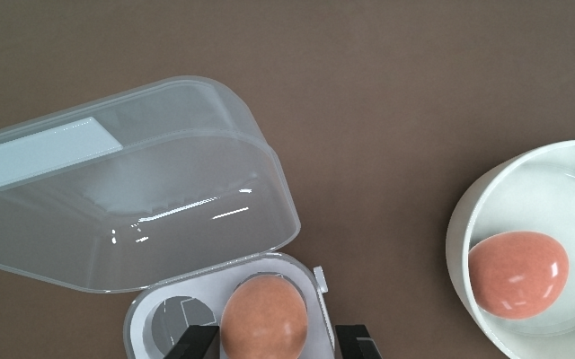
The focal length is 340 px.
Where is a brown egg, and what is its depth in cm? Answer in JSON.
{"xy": [253, 324], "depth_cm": 13.8}
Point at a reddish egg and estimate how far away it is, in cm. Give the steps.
Position in the image: (535, 265)
Edges: (518, 230), (518, 319)
Size in the image = 319 − 230 = 89 px
Physical size ≈ 4.3 cm
Distance = focal length × physical size ÷ size in the image = 340 × 4.3 ÷ 89 = 16.4 cm
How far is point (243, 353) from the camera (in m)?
0.137
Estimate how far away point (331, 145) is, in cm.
20.4
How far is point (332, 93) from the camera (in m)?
0.205
